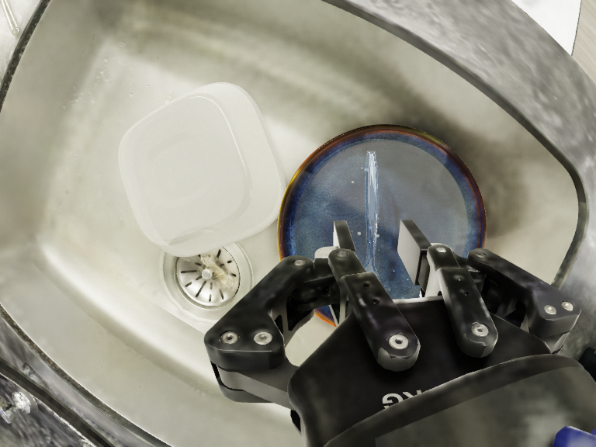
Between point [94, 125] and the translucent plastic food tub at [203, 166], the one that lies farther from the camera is point [94, 125].
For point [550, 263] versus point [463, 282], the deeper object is point [550, 263].
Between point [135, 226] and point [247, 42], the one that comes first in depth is point [247, 42].
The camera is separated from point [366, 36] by 189mm.
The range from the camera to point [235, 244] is 329mm.
